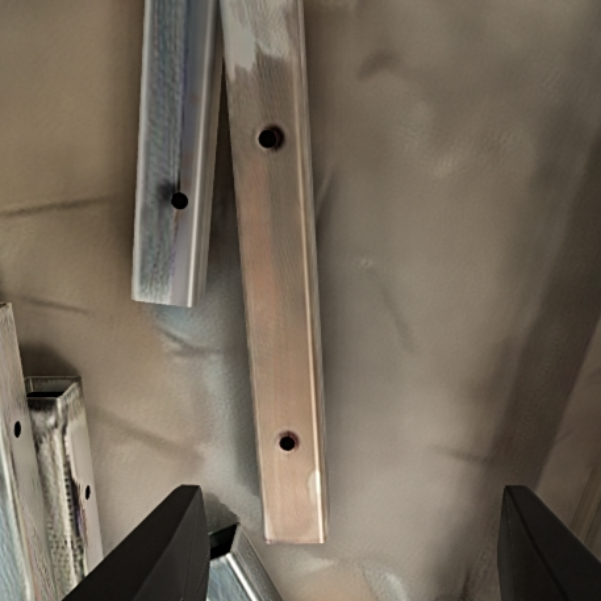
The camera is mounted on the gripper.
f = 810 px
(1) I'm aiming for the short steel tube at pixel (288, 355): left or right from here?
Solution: Left.
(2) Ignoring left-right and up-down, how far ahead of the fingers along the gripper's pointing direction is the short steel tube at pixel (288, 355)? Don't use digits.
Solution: Seventy-two millimetres.
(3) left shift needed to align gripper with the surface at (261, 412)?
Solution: Yes.
